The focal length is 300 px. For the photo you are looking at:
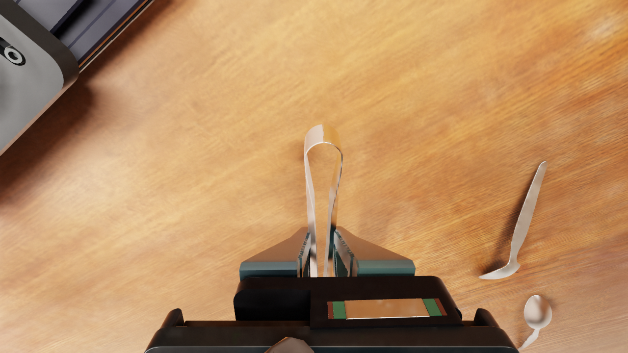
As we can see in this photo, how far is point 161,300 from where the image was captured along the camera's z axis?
0.927ft

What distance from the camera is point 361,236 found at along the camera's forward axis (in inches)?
9.29

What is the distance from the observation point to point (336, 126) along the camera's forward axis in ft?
0.572

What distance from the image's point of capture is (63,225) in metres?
0.216

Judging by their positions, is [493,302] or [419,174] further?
[493,302]

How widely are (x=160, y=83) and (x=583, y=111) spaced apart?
23.9 cm

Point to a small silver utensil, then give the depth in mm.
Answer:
(504, 271), 241 mm

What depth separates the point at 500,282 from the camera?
0.936 ft

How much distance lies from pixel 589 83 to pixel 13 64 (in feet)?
0.865

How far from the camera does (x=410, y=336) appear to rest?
3.17 inches

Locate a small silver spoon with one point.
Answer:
(537, 316)

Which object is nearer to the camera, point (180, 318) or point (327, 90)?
point (180, 318)

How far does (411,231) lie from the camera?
23.4 cm

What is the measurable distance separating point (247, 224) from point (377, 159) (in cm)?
10.7

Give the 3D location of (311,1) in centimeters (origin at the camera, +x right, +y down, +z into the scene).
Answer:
(-0.1, -7.9, 13.4)

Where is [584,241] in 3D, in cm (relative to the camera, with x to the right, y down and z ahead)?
(22.8, 5.5, 25.1)

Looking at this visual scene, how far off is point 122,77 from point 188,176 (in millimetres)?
67

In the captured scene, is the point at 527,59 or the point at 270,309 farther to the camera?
the point at 527,59

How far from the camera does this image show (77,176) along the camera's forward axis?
0.190m
